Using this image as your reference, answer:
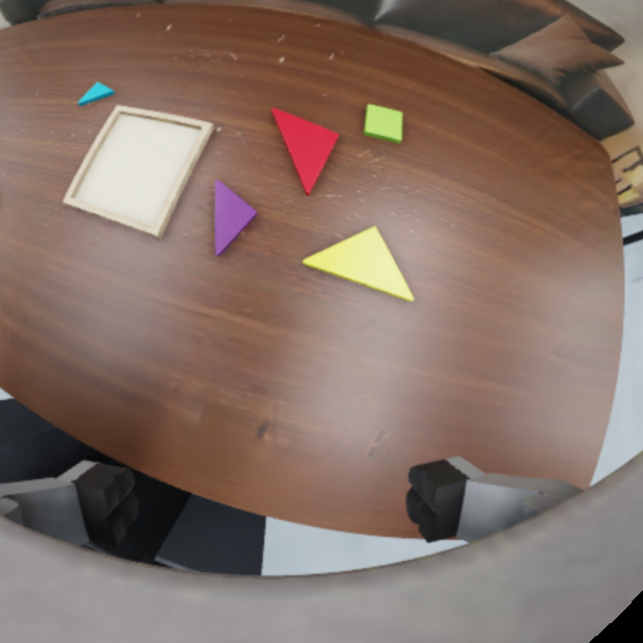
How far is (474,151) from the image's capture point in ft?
1.26

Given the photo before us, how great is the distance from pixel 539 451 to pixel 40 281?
713 mm

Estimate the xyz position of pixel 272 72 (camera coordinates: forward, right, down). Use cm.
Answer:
(35.5, -6.0, -33.9)

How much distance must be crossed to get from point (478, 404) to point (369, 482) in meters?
0.16

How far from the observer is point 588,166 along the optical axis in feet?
1.38

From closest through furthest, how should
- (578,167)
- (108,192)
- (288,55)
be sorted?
(108,192), (288,55), (578,167)

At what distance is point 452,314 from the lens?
369 mm

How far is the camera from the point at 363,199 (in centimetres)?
36.1

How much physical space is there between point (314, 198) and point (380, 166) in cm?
9.7

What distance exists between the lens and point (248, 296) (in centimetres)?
34.1

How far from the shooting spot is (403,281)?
1.159 feet

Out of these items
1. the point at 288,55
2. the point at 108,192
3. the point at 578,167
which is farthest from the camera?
the point at 578,167

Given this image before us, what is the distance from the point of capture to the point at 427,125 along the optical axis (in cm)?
37.8

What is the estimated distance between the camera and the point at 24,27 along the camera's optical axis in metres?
0.29

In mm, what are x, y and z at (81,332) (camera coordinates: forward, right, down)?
(315, -280, 23)

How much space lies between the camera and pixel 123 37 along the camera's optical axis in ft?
1.07

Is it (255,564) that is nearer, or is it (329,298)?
(329,298)

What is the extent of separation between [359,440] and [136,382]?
0.836ft

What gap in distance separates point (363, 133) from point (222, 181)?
0.619 ft

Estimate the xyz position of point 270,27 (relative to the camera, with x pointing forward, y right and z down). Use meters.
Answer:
(0.358, -0.066, -0.452)

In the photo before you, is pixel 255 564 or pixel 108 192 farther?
pixel 255 564

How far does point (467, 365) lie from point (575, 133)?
1.663 feet
